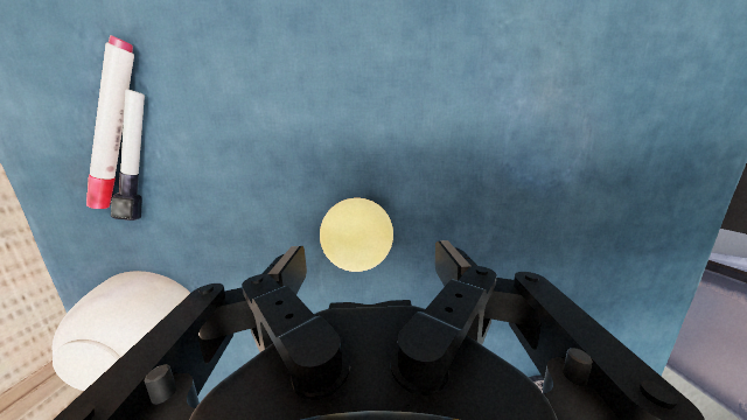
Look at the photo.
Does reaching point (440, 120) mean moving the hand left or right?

right

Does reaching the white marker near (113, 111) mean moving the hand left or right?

left

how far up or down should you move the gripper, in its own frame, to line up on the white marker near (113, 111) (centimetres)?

up 9.9 centimetres

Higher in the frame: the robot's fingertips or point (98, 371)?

the robot's fingertips

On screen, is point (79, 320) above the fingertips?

no

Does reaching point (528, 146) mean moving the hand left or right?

right

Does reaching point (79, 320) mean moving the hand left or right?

left

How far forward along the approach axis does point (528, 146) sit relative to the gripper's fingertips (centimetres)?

7.8 centimetres

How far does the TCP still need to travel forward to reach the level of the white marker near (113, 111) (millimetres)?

60 millimetres

